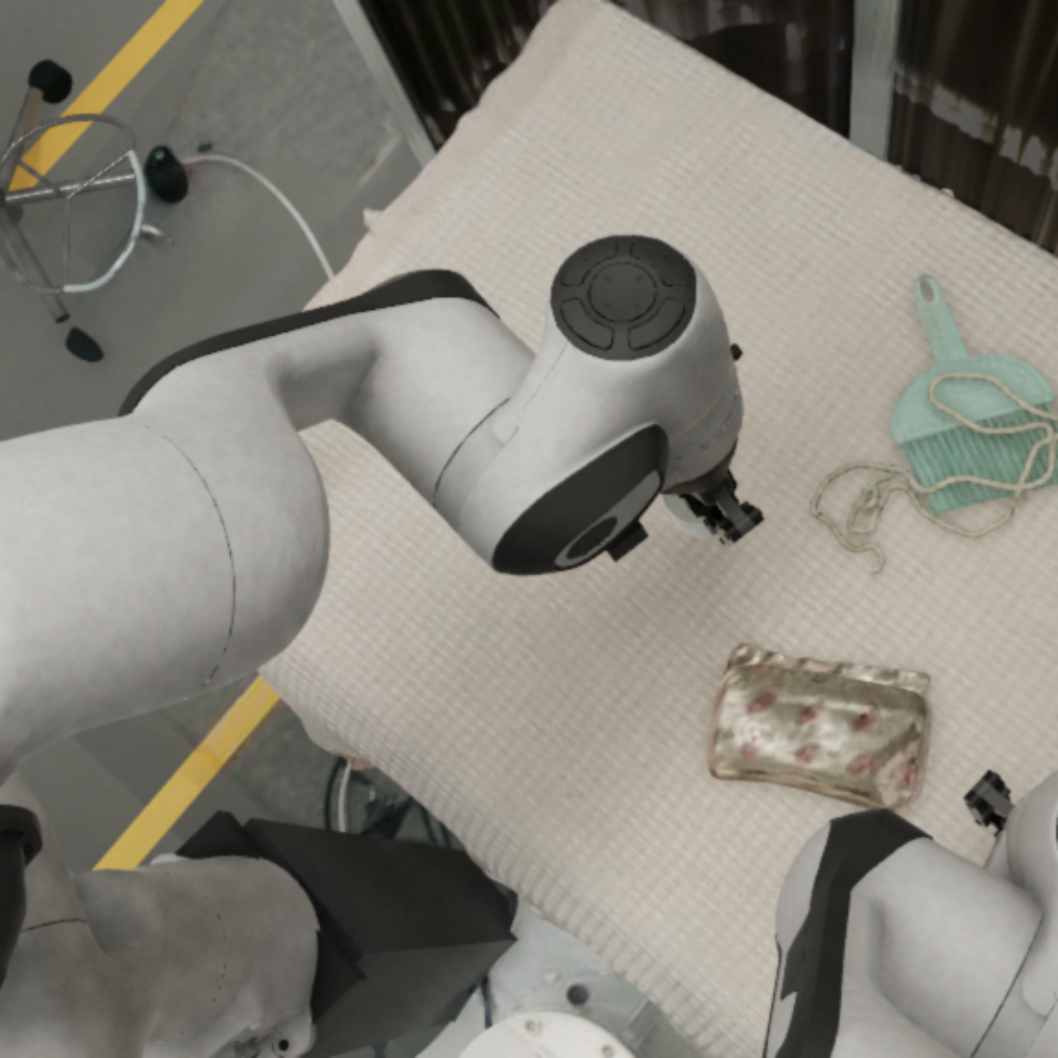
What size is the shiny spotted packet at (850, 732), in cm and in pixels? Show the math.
Actual size ≈ 15.3 cm
Edge pixels: (712, 710), (929, 746)
Size in pixels = √((929 - 712)² + (746 - 710)²) = 220 px
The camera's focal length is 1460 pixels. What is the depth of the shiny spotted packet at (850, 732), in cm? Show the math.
Distance from the camera = focal length × actual size / size in pixels = 1460 × 15.3 / 220 = 101.5 cm
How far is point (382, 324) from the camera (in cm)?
73.0
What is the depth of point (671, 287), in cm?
68.4
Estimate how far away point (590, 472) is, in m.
0.709
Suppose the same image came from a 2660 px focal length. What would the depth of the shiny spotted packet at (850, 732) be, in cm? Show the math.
Distance from the camera = focal length × actual size / size in pixels = 2660 × 15.3 / 220 = 185.0 cm
